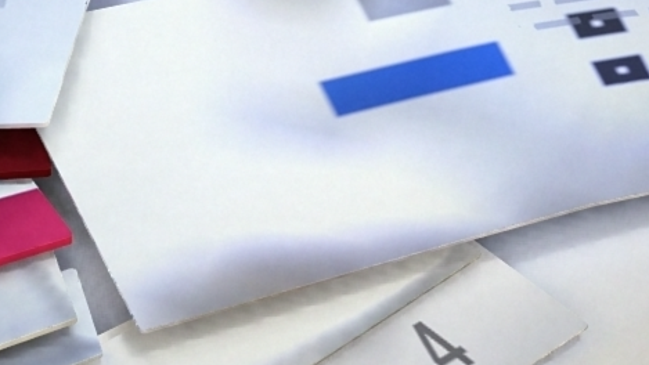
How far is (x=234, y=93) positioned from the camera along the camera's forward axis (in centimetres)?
75.6

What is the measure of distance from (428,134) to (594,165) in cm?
2.4

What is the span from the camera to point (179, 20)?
2.514 ft

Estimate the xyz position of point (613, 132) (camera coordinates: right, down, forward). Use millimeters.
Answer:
(41, -7, 755)

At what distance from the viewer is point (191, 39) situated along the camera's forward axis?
76.3 centimetres

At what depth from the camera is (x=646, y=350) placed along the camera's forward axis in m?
0.737

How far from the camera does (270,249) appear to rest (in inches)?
28.92

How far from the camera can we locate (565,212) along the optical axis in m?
0.743

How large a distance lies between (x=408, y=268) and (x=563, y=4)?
0.056 meters

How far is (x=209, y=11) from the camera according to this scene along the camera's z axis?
76.8 cm

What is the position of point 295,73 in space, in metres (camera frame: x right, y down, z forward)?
(-0.004, -0.016, 0.759)

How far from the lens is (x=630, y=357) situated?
73.6 centimetres

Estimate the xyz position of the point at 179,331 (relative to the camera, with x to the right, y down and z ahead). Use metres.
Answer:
(-0.020, 0.021, 0.730)

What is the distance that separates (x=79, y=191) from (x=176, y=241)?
16mm

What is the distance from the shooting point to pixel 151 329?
0.723m
